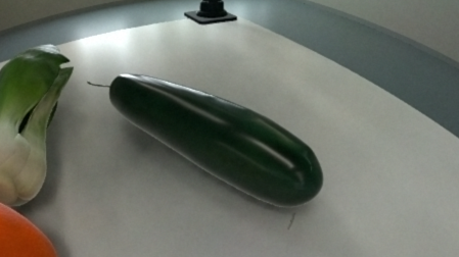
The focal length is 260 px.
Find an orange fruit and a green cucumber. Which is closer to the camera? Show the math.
Orange fruit: at (6, 256), depth ≈ 5.8 cm
Green cucumber: at (193, 125), depth ≈ 13.8 cm
Depths: 5.8 < 13.8
Closer: orange fruit
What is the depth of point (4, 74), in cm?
14.8
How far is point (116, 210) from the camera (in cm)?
12.6
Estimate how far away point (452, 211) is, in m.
0.123
